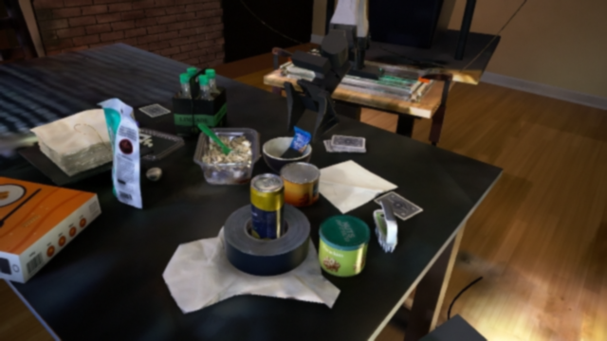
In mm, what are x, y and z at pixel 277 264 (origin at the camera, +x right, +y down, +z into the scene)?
(-43, 157, 689)

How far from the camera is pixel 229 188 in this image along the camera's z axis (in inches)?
36.52

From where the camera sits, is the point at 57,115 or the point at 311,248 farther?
the point at 57,115

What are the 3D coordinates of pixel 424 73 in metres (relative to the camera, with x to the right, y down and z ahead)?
(0.423, -0.340, 1.448)

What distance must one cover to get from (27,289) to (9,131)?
672 millimetres

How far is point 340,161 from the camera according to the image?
105.5 centimetres

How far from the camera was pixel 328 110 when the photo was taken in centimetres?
94.9

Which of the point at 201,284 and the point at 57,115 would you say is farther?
the point at 57,115

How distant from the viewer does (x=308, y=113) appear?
1321mm

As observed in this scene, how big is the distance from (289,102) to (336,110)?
1.643 ft

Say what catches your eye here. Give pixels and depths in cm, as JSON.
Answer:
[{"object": "green lidded jar", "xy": [341, 266], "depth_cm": 69.4}, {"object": "scrub brush", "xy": [383, 221], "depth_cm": 79.9}, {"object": "drink can", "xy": [268, 224], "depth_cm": 69.7}, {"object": "white paper", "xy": [199, 272], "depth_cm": 69.7}, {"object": "thick dark ring", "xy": [250, 258], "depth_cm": 68.1}]

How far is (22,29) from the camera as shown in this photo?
1914mm

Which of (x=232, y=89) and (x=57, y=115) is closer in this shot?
(x=57, y=115)

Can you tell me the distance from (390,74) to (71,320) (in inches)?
49.10

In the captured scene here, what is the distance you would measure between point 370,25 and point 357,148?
956 millimetres

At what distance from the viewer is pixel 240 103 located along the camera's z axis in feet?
4.49

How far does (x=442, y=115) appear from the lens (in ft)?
4.51

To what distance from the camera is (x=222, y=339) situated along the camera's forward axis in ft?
1.94
